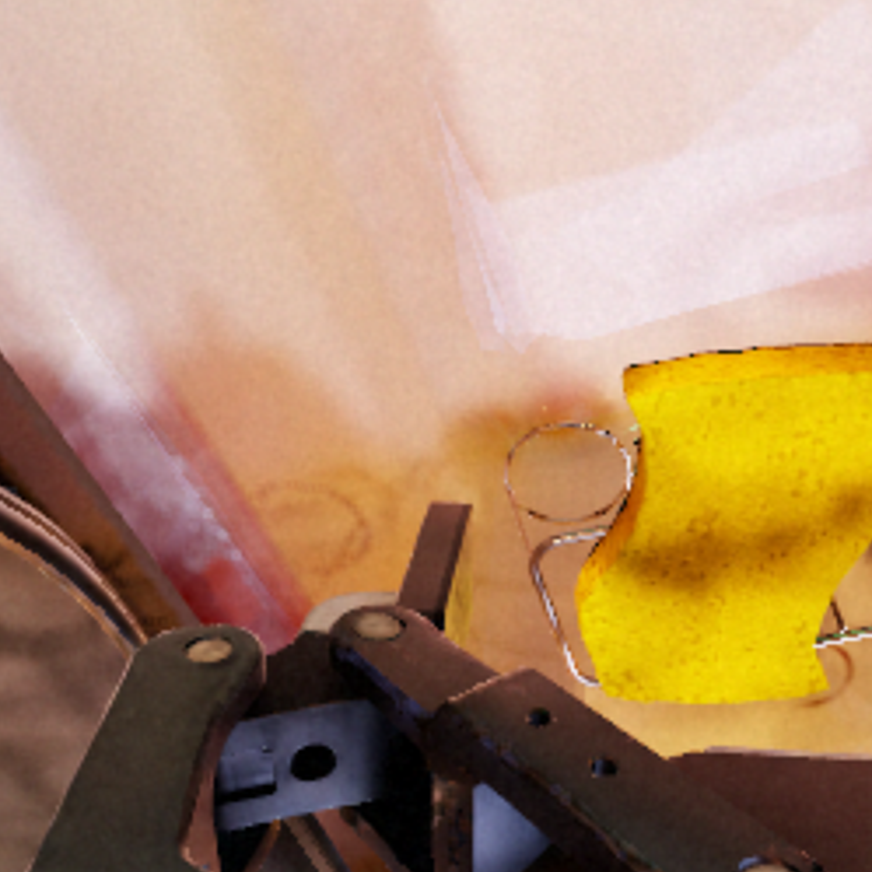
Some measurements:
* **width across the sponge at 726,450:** 6.7 cm
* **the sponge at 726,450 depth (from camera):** 23.7 cm
